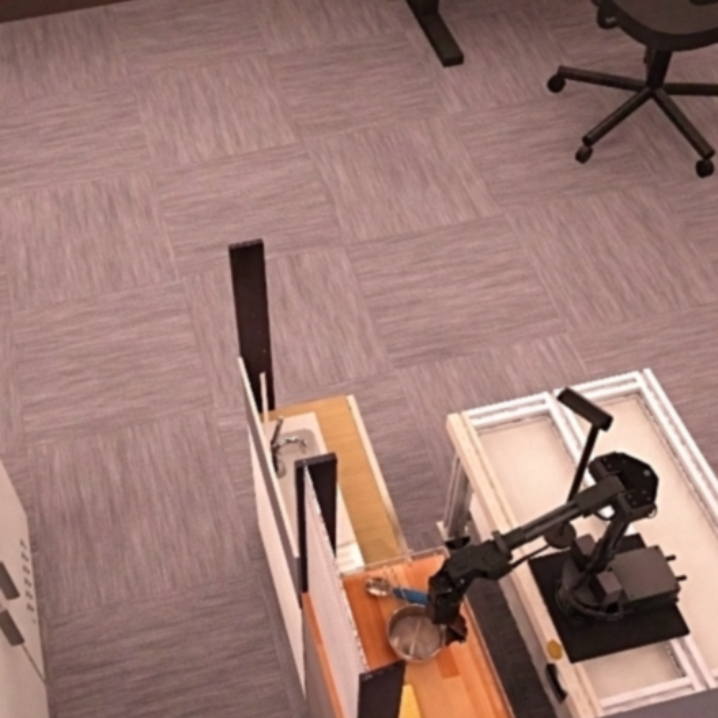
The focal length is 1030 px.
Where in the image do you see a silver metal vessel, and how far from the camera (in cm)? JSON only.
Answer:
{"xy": [407, 641], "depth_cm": 174.4}

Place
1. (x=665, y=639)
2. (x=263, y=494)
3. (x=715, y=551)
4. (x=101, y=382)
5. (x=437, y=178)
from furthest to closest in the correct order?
(x=437, y=178) → (x=101, y=382) → (x=263, y=494) → (x=715, y=551) → (x=665, y=639)

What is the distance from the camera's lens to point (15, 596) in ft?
6.396

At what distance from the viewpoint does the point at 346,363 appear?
2823mm

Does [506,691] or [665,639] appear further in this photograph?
[506,691]

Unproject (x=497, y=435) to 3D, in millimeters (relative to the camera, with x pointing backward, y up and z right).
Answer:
(-2086, -156, 274)

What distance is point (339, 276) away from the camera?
9.951 feet

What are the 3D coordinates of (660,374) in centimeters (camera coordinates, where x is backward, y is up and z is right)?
(-282.1, -4.6, 79.8)

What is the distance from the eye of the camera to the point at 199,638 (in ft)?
7.526

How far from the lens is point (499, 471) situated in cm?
203.1

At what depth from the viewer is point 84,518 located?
8.160ft

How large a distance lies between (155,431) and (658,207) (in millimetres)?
1678

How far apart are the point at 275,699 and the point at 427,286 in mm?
1305

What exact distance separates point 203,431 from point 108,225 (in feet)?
2.827

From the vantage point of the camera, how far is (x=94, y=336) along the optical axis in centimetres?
286.8

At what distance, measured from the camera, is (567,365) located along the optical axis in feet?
9.302

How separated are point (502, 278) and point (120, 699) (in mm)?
1598
